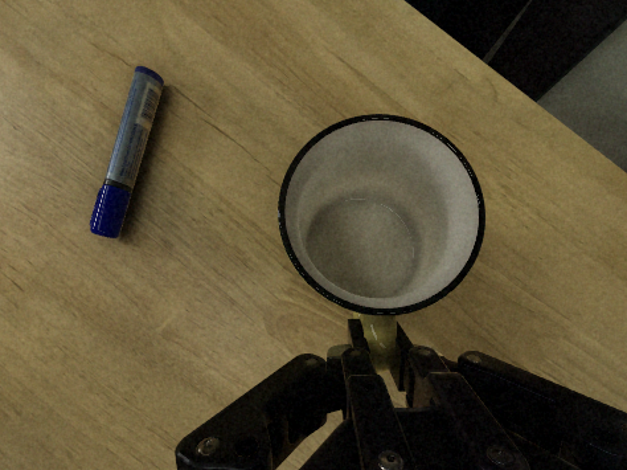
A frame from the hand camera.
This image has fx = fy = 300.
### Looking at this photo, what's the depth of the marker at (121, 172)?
0.215 m

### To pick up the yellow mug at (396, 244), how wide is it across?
0.096 m

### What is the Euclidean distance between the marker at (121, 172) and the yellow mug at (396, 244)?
0.202 m

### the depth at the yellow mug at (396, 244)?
0.217 m

